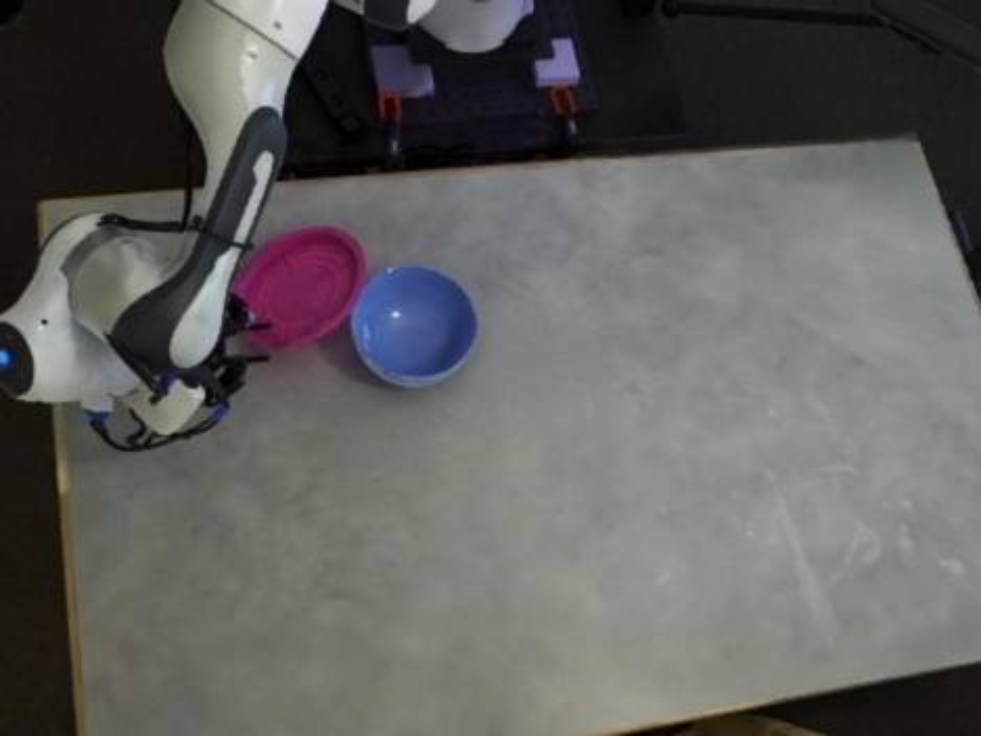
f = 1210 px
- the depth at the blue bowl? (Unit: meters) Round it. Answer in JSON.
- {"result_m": 1.5}
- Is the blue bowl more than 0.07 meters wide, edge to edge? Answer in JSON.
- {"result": true}
